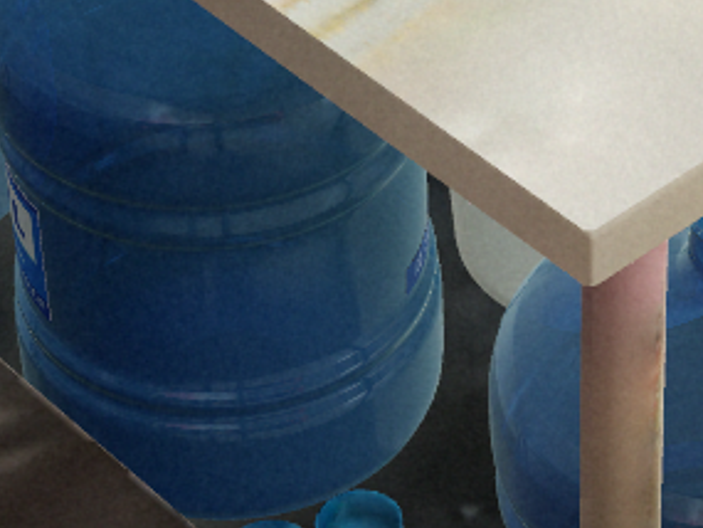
Looking at this photo, what's the depth of the spot at (30, 203)?
2.44 metres

i need the depth for the blue cap @ (366, 516)
2.55 metres

What's the distance from my viewpoint to the spot at (400, 516)?
2.52 metres

Determine whether the spot at (33, 255) is located at a distance greater than 5 metres from the camera. (yes/no)
no

From where this photo was taken, how far away is the spot at (398, 526)?
2.54 metres

I'd like the distance from the camera to the spot at (30, 272).
2.49 metres

Need depth of the spot at (11, 193) from the camera.
2.48 metres

